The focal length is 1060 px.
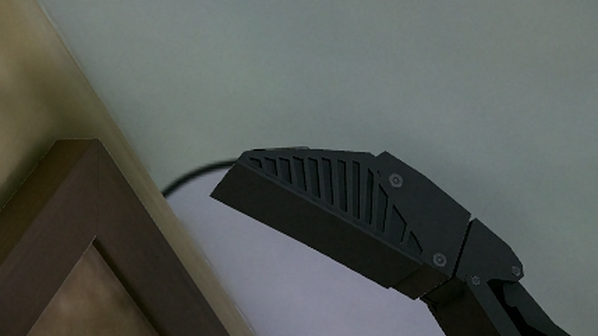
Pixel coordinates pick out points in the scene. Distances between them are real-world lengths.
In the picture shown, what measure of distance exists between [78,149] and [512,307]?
0.15 meters

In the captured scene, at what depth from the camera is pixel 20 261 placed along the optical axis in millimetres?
333

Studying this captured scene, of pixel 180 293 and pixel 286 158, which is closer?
pixel 286 158

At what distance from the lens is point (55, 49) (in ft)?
1.22

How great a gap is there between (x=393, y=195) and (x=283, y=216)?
34mm

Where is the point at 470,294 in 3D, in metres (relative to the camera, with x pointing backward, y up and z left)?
(-0.322, -0.039, -0.052)

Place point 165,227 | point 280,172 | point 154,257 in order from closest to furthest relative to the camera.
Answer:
point 280,172, point 154,257, point 165,227

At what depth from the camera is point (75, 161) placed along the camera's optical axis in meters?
0.35

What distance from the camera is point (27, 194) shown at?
0.35m

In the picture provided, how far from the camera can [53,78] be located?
0.37 metres

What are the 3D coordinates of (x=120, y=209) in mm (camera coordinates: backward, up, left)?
(-371, -15, 62)

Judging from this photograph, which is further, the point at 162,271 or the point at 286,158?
the point at 162,271

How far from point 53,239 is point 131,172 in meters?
0.07

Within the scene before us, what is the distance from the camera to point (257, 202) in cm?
32.4

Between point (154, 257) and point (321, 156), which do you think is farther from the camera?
point (154, 257)

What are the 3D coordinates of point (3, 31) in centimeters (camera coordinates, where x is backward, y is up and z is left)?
(-35.4, 4.5, 9.8)

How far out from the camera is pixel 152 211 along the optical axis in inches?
16.36

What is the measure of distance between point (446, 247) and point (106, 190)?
0.12m

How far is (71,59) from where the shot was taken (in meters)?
0.38

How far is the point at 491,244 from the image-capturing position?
1.087 ft

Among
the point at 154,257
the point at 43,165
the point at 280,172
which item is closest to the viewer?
the point at 280,172

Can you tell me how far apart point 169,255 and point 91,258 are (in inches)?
1.42

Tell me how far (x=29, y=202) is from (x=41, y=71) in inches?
1.93
